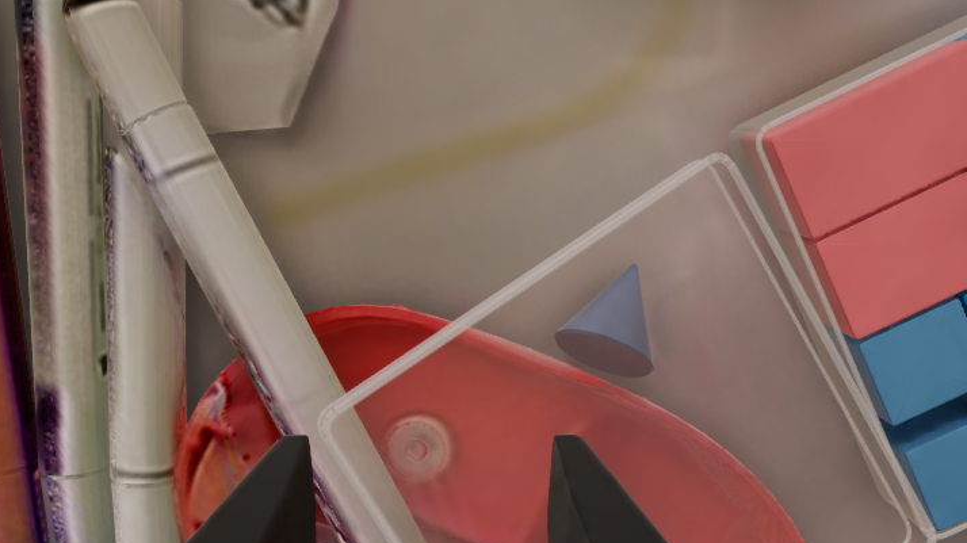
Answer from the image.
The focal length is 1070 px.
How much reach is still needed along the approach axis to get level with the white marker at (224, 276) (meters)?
0.063 m.

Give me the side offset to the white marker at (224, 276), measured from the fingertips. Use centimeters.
Left 3.7 cm.

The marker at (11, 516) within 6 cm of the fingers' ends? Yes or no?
No.

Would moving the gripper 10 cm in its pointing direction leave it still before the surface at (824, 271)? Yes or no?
No.

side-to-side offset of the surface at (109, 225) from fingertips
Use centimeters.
Left 6.1 cm.

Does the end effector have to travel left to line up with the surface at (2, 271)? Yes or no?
Yes.

